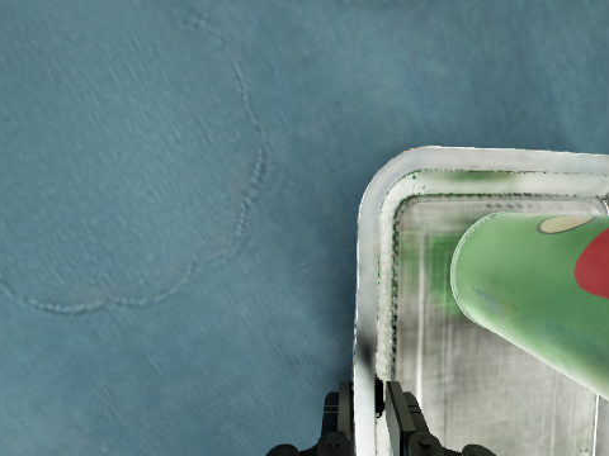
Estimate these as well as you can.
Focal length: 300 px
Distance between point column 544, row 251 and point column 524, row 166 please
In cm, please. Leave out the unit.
6.1

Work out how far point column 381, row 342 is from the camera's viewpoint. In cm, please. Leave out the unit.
14.6

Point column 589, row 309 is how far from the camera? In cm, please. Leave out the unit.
7.9

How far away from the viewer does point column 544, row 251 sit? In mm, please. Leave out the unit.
101

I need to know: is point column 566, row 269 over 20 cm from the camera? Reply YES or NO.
NO.

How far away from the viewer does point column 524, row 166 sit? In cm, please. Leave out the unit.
13.9

